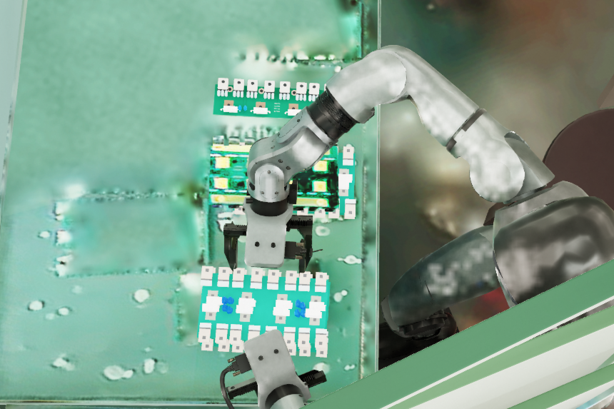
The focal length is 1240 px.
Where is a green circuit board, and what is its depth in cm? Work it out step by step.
Position in the image: (287, 103)
Opposite edges: (268, 117), (270, 80)
Apparent size = sqrt((270 - 268)**2 + (117 - 80)**2) = 37 px
Actual size ~ 5.4 cm
Depth = focal length * actual size / apparent size = 1240 * 5.4 / 37 = 181.0 cm
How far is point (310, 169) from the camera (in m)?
1.72
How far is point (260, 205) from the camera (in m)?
1.58
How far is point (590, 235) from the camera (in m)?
1.26
